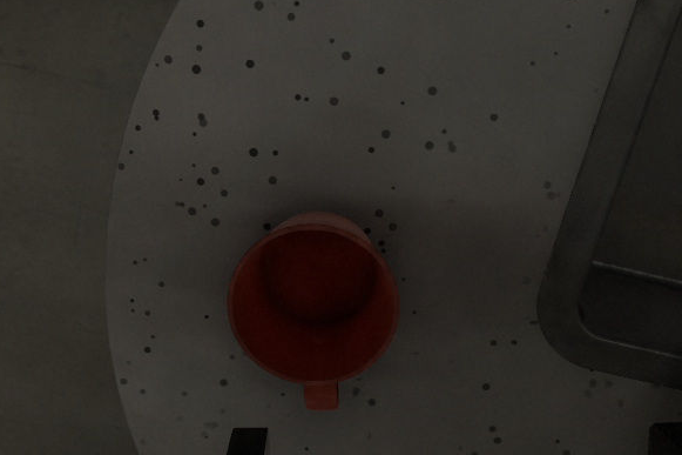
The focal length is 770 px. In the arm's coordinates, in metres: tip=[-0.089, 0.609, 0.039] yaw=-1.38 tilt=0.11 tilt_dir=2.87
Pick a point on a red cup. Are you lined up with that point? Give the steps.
Red cup: at (311, 301)
Going straight down, the gripper lands at: (409, 247)
Offset right in the picture ≈ -0.038 m
Offset up in the picture ≈ -0.020 m
Picture right, in the arm's axes = (cos(yaw), sin(yaw)) = (cos(-1.38), sin(-1.38)) = (0.190, -0.982)
Picture up, in the arm's axes = (-sin(yaw), cos(yaw)) = (0.982, 0.190)
Move = offset right × picture right + offset up × picture up = -0.038 × (0.190, -0.982) + (-0.020) × (0.982, 0.190) = (-0.027, 0.034) m
Target = tip + move = (-0.089, 0.609) + (-0.027, 0.034) = (-0.116, 0.643) m
Length of the move = √((-0.027)² + 0.034²) = 0.043 m
Lined up (within 0.02 m)? 0.043 ≥ 0.02, so no
